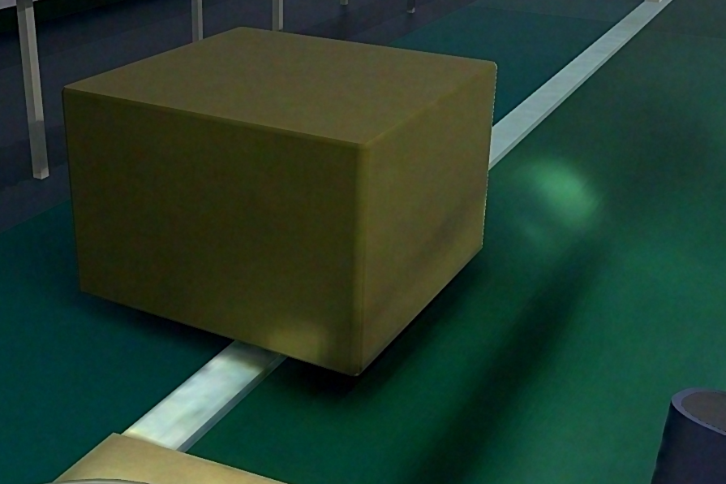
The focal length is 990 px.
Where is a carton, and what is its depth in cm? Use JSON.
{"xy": [206, 205], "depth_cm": 82.0}
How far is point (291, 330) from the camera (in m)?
0.819
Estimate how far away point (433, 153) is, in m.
0.849
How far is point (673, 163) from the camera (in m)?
1.393
